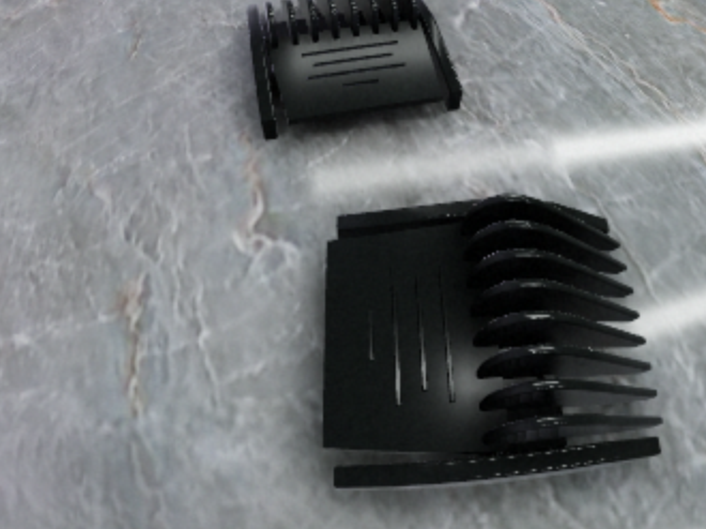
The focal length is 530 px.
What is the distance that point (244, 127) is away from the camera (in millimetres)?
111

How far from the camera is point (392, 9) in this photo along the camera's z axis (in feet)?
0.36

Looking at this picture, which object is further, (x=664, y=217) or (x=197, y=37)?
(x=197, y=37)

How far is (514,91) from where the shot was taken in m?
0.12

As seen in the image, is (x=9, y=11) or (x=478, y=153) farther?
(x=9, y=11)

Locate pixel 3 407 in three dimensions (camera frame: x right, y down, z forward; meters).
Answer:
(-0.063, 0.029, 0.080)

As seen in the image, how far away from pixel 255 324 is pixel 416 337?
28mm

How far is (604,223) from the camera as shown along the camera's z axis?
0.09m

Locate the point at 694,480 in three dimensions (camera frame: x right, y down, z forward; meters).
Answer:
(0.058, 0.040, 0.074)

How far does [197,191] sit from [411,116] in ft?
0.16

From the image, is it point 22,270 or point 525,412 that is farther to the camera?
point 22,270

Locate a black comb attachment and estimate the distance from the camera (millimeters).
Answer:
[493, 279], 79 millimeters

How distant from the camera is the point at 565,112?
114 mm

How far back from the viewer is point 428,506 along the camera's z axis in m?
0.07

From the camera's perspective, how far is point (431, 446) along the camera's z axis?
0.07m

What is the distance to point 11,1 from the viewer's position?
0.469 feet

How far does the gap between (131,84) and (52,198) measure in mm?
36

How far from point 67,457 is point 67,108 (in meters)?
0.08
